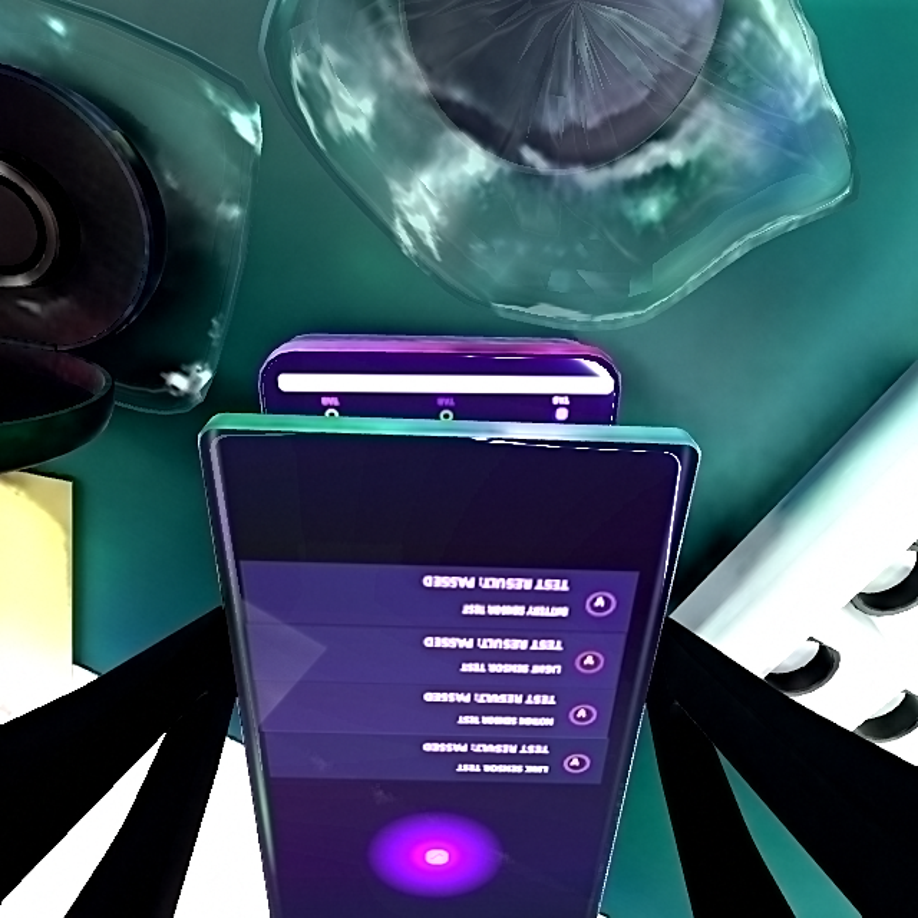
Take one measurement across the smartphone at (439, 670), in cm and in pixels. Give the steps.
True size ≈ 7.2 cm
Opposite edges: (231, 664), (650, 678)
Size in the image = sqrt((650 - 231)^2 + (678 - 664)^2) = 419 px
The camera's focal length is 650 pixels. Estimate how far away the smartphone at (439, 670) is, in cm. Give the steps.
Distance = focal length * true size / size in the image = 650 * 7.2 / 419 = 11.2 cm
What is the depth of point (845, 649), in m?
0.17
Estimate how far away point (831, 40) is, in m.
0.13
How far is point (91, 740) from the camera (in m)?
0.07
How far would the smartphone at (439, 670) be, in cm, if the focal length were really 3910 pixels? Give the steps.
Distance = focal length * true size / size in the image = 3910 * 7.2 / 419 = 67.2 cm
